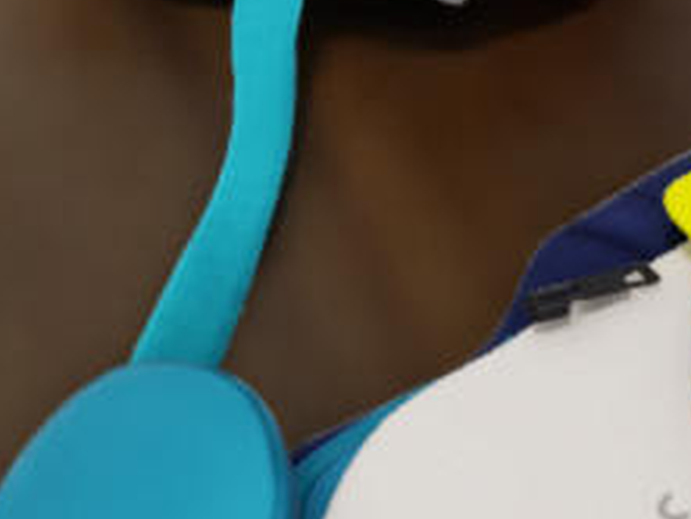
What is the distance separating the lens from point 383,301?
29.8 centimetres

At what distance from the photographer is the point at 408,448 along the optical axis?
0.220 metres

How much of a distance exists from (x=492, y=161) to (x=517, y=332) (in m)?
0.101

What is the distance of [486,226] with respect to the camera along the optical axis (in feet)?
1.022

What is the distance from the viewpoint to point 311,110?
1.183ft

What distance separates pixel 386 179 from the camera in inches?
13.07

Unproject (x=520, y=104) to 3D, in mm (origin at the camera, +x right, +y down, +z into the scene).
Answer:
(60, -52, 345)

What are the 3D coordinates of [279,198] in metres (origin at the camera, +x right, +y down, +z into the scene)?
(-0.022, -0.020, 0.334)

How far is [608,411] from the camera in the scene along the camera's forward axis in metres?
0.212

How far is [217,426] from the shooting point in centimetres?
23.3

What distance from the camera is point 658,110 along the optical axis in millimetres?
332

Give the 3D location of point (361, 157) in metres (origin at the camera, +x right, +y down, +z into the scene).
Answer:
(0.005, -0.034, 0.341)

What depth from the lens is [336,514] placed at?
216mm

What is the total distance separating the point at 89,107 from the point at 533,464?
9.48 inches

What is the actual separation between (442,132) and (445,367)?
9.6 cm
